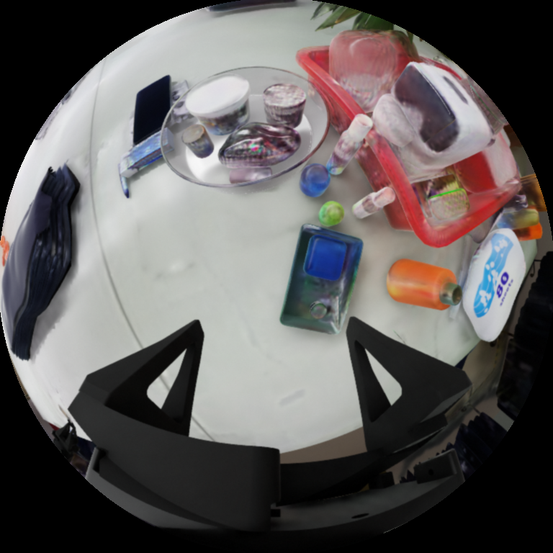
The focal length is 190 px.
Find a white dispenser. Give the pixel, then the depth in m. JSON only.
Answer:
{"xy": [426, 122], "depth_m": 0.080}

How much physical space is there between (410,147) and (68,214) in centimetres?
54.7

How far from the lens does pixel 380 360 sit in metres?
0.070

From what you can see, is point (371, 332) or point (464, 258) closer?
point (371, 332)

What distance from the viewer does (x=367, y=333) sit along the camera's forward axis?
0.083 metres

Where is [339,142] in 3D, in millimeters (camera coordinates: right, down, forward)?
(62, -132, 151)

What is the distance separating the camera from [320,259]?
19.6 cm

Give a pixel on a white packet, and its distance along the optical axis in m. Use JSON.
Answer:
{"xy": [483, 301], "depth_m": 0.177}

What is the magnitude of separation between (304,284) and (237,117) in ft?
0.741

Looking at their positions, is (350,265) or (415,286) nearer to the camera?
(415,286)

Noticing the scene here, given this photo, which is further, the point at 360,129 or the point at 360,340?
the point at 360,129

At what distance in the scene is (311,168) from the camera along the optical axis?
0.177 meters

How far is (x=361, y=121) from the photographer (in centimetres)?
11.0

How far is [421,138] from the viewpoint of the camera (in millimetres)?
96

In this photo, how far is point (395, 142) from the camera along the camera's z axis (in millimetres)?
124

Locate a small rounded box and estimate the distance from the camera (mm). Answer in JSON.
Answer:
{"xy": [459, 205], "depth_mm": 129}

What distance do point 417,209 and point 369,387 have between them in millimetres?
155

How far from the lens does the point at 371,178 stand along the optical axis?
19.7cm

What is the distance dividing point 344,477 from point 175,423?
0.081 meters

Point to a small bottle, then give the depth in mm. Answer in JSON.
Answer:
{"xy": [367, 209], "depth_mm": 179}

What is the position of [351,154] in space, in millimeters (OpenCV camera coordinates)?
(76, -123, 156)
